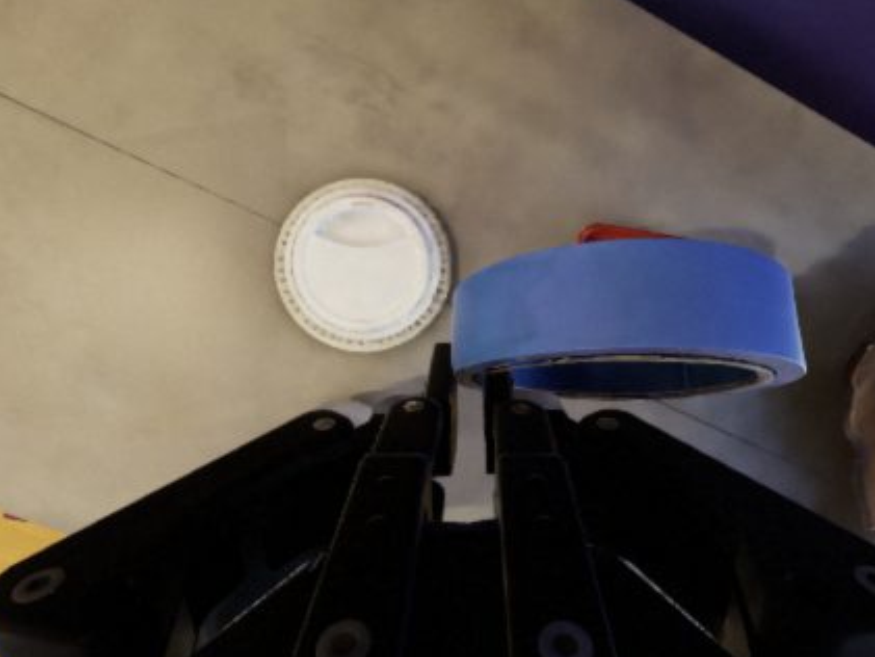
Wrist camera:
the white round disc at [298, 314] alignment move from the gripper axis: 106 mm left, then 34 mm down
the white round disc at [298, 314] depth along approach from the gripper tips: 141 mm
